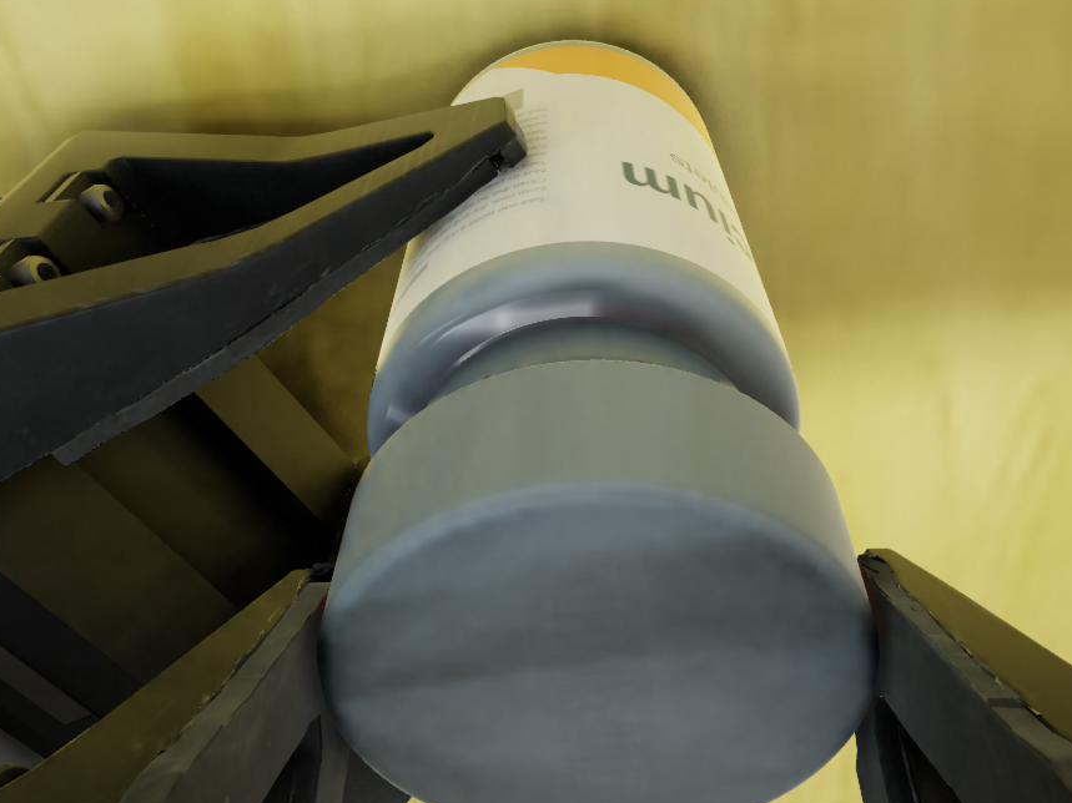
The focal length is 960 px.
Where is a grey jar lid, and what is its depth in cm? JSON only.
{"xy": [649, 535], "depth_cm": 7.4}
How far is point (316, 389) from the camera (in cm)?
20.4
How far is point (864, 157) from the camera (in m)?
0.18
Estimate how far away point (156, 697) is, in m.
0.07
